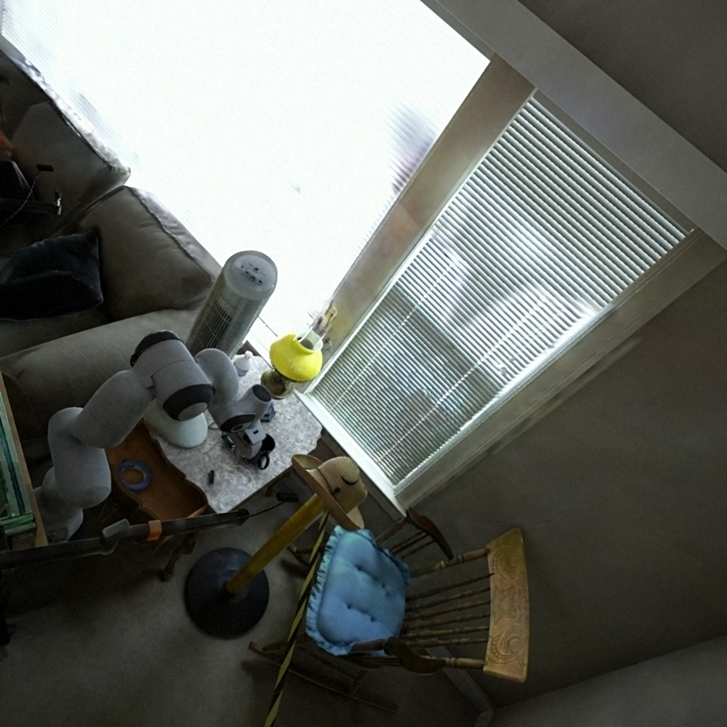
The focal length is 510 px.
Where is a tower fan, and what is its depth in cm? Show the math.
Location: (234, 321)
Opposite edges: (207, 294), (256, 320)
Size in pixels = √((256 − 207)² + (320 − 294)²) = 55 px
Physical size ≈ 15.1 cm
Distance from the camera = focal length × physical size / size in pixels = 510 × 15.1 / 55 = 140.0 cm
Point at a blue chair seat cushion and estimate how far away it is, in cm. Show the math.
Location: (345, 609)
Opposite edges: (348, 654), (370, 531)
Size in pixels = √((370 − 348)² + (654 − 531)²) = 125 px
Physical size ≈ 47.3 cm
Distance from the camera = focal length × physical size / size in pixels = 510 × 47.3 / 125 = 193.0 cm
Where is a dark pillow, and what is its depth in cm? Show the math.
Location: (25, 289)
Opposite edges: (44, 239), (53, 317)
Size in pixels = √((53 − 44)² + (317 − 239)²) = 79 px
Physical size ≈ 28.8 cm
Distance from the camera = focal length × physical size / size in pixels = 510 × 28.8 / 79 = 185.9 cm
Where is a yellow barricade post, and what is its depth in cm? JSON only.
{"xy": [224, 582], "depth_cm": 206.2}
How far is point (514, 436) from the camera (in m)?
1.843
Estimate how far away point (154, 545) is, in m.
1.620
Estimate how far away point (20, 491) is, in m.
1.176
